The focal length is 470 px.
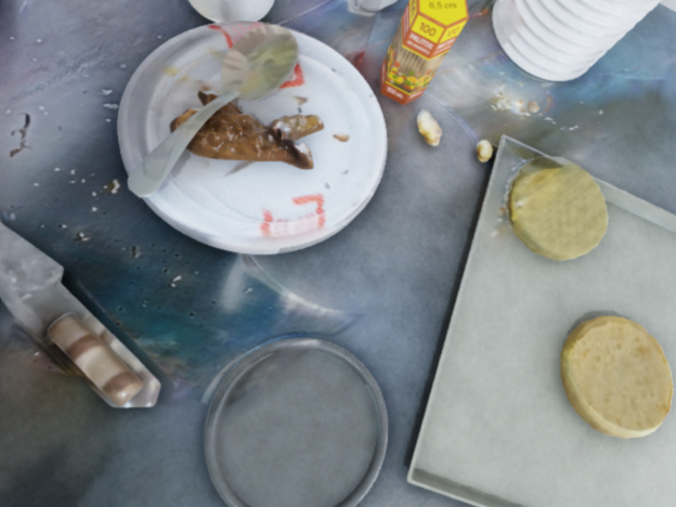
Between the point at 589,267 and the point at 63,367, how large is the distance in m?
0.354

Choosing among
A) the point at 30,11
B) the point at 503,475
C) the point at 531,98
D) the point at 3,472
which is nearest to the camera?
the point at 3,472

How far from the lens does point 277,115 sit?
0.328m

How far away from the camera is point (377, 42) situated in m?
0.366

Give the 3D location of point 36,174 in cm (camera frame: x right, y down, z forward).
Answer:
(-17.9, -4.7, 29.1)

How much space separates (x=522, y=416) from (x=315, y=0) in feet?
1.118

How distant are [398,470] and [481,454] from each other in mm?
55

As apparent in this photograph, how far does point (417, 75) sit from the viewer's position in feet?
1.052

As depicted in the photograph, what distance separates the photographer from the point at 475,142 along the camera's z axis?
358 millimetres

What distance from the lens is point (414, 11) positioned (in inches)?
11.09

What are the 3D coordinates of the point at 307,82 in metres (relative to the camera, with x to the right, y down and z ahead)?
(-0.022, -0.123, 0.340)

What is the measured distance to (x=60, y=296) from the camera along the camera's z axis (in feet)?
0.879

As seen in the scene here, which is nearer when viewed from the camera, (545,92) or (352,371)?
(352,371)

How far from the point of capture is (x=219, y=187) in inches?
12.05

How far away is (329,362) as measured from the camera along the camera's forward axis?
11.34 inches

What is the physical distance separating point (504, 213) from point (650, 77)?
22.4cm

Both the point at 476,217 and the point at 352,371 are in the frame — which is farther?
the point at 476,217
